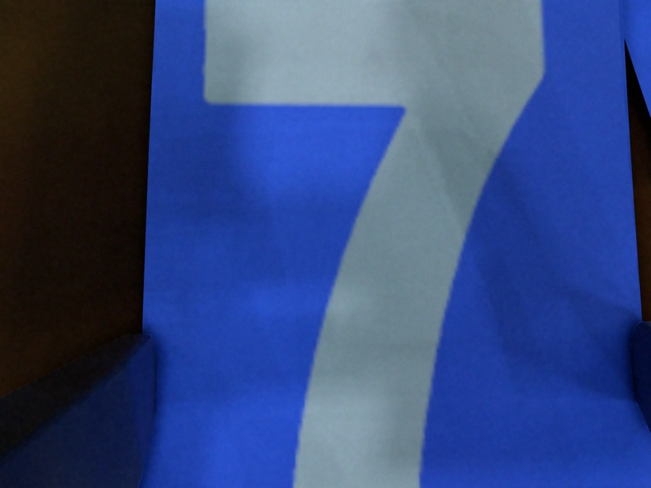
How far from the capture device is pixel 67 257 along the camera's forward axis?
0.14 m

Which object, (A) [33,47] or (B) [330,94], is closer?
(B) [330,94]

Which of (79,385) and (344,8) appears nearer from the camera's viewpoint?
(79,385)

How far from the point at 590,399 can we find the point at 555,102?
4.7 centimetres

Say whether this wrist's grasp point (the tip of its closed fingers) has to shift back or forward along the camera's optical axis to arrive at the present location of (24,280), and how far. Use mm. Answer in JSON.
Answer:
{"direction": "forward", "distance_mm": 26}

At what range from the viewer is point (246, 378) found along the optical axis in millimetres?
109

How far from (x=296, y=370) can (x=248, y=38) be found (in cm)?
5.5

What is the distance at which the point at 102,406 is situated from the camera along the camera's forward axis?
0.09 m

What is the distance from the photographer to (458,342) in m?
0.11

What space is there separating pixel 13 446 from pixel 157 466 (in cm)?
4.1

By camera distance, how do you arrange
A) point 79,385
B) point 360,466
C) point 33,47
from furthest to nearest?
1. point 33,47
2. point 360,466
3. point 79,385

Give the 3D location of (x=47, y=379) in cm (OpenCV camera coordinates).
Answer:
(-3.4, 1.7, 8.7)

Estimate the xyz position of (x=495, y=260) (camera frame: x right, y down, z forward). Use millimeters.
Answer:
(27, 3, 112)

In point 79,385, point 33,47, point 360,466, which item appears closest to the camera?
point 79,385

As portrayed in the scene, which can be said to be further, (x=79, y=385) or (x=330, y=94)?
(x=330, y=94)

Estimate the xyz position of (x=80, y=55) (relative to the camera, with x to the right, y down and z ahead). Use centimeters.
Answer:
(-5.0, -3.8, 14.4)

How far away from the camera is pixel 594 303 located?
0.363 ft

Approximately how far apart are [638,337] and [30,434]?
0.275ft

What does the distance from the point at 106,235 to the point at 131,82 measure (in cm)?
3.2

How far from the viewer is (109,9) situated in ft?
0.48

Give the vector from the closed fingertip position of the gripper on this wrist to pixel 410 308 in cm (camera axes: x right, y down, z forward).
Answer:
(0.4, -0.8, 0.0)

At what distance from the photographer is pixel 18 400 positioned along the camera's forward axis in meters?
0.08

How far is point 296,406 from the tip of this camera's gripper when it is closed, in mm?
15

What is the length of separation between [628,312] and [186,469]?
0.235 feet

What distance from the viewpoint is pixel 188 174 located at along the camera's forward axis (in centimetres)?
11.5

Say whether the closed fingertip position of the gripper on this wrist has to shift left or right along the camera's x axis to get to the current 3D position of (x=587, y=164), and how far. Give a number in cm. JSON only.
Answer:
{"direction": "right", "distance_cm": 3.3}

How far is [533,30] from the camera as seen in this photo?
0.12m
